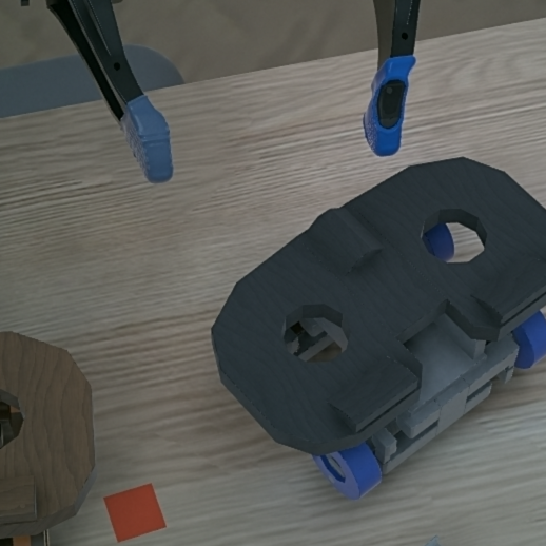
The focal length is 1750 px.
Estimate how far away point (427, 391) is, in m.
0.664
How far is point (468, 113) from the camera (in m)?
0.795
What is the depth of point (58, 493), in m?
0.607
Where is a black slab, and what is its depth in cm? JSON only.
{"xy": [385, 327], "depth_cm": 65.1}
